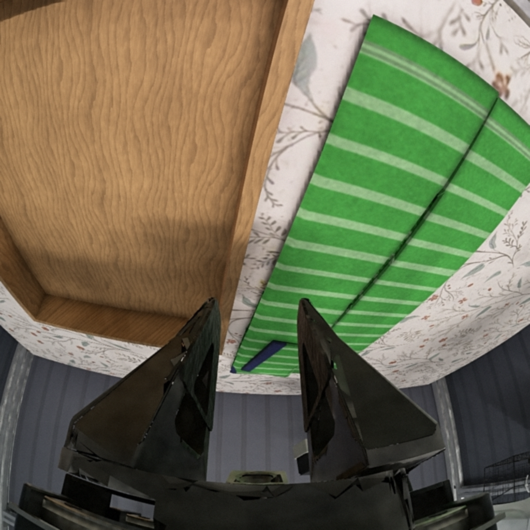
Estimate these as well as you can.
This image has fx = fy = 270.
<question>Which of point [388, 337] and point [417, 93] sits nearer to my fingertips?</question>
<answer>The answer is point [417, 93].</answer>
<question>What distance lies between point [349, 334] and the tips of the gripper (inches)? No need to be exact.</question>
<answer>Looks like 9 inches.</answer>
